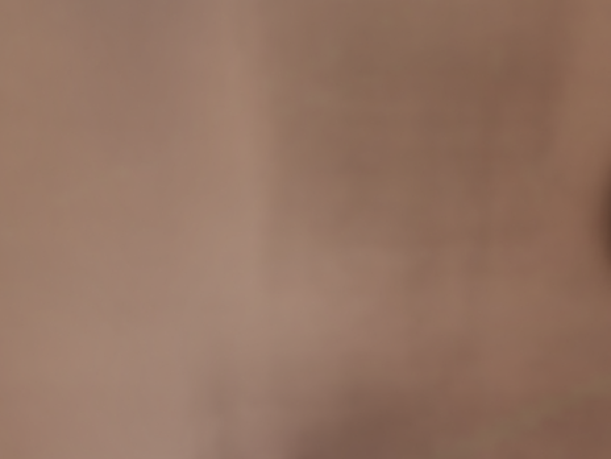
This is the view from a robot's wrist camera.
depth of the point at 244,57 = 9.0 in
the point at 117,12 camera depth = 8.9 in
the point at 389,17 or the point at 84,342 in front = the point at 389,17
sensor-to-point at 432,313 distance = 9.9 in
lens-to-point at 28,139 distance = 9.4 in
the point at 30,104 camera depth = 9.3 in
